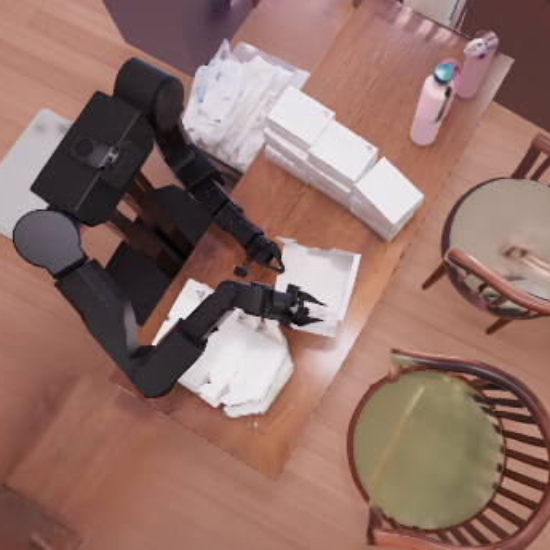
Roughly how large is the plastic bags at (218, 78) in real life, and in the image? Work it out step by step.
True size ≈ 31.9 cm
Endpoints: (211, 119), (226, 40)
Size in pixels = √((226 - 211)² + (119 - 40)²) = 80 px
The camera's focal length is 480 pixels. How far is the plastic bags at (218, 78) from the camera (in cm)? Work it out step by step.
Distance from the camera = focal length · true size / size in pixels = 480 · 31.9 / 80 = 191.4 cm
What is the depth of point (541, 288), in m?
1.74
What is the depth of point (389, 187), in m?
1.33
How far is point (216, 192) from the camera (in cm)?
134.8
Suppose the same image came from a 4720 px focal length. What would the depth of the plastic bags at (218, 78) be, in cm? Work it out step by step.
Distance from the camera = focal length · true size / size in pixels = 4720 · 31.9 / 80 = 1882.1 cm
